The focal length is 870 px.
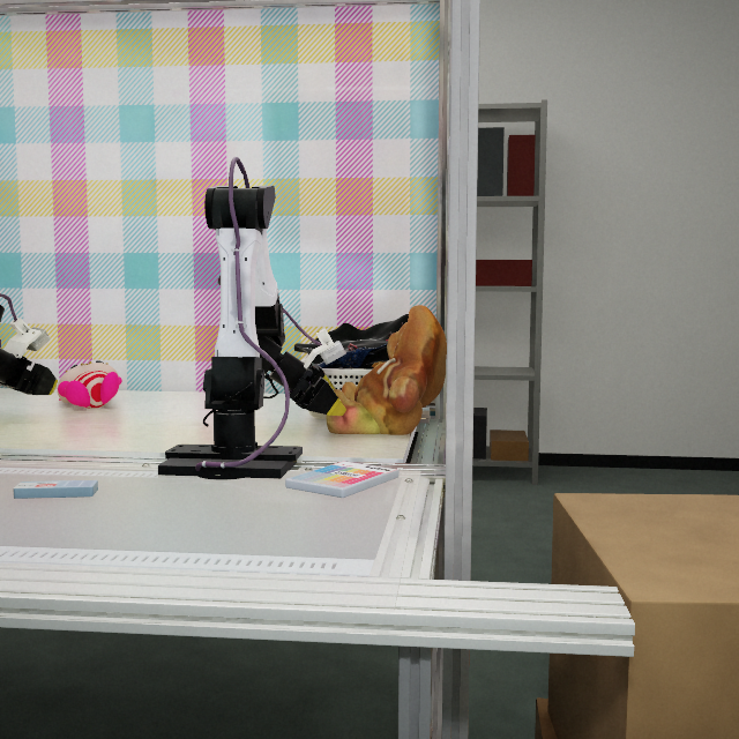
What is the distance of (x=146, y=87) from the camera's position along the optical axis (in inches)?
81.89

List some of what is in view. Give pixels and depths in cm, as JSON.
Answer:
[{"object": "brown teddy bear", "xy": [422, 340], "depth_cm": 157.0}]

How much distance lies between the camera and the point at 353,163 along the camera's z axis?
80.69 inches

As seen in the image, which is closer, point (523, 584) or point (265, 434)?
point (523, 584)

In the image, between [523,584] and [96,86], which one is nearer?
[523,584]

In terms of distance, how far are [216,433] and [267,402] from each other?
0.661 m

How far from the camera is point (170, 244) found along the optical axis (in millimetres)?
2116

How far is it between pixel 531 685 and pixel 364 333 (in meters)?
1.058

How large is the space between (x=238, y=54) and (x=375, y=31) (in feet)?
1.073

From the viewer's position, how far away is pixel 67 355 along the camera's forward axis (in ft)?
7.122

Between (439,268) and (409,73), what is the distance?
455 mm

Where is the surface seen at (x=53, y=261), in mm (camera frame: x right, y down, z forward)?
(-778, -266, 2151)

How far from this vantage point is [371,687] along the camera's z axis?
2.266 meters

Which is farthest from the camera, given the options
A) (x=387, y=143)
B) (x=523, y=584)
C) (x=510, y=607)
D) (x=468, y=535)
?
(x=387, y=143)

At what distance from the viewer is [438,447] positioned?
69.59 inches

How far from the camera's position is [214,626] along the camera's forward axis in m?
0.781

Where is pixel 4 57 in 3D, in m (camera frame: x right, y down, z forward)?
(-0.882, -0.754, 2.106)

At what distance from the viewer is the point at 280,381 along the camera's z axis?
1565mm
